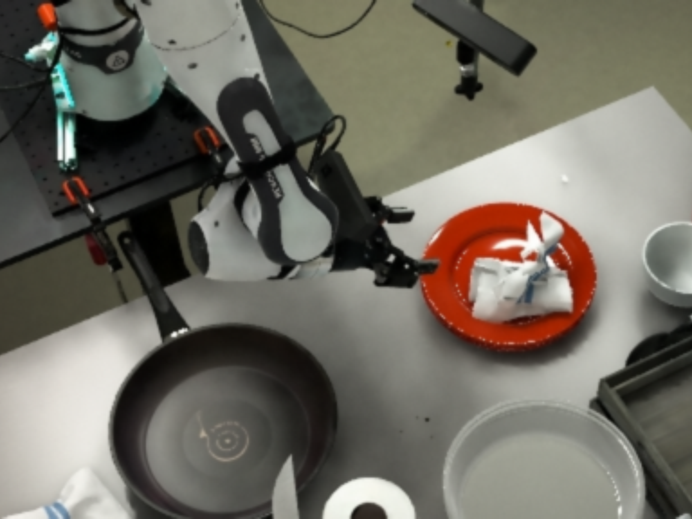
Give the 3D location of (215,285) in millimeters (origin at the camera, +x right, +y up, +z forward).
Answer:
(-197, -39, 2093)

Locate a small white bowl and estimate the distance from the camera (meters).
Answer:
(682,249), 2.066 meters

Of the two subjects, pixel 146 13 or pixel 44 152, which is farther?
pixel 44 152

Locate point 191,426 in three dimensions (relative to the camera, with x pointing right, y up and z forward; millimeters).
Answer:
(-216, -234, 1947)

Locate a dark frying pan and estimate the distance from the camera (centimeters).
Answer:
(220, 460), 191.4 centimeters

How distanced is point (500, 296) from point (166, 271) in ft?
1.993

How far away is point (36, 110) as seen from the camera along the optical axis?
6.927 feet

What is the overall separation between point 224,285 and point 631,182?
0.661m

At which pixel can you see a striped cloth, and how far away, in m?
(509, 291), 1.962 m

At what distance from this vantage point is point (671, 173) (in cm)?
218.5

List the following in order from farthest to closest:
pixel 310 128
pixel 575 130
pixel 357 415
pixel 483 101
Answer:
pixel 483 101 → pixel 575 130 → pixel 310 128 → pixel 357 415

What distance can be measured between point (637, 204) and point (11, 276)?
166.9 centimetres

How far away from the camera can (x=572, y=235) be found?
2.080m

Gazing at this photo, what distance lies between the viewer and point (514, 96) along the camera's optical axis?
139.19 inches

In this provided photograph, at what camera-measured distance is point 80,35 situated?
1.922 m

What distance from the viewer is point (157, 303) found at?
199.4 centimetres

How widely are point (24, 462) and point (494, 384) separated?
2.191ft

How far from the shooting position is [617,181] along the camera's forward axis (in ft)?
7.153

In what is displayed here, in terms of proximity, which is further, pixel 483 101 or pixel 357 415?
pixel 483 101

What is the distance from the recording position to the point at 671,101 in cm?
350.4
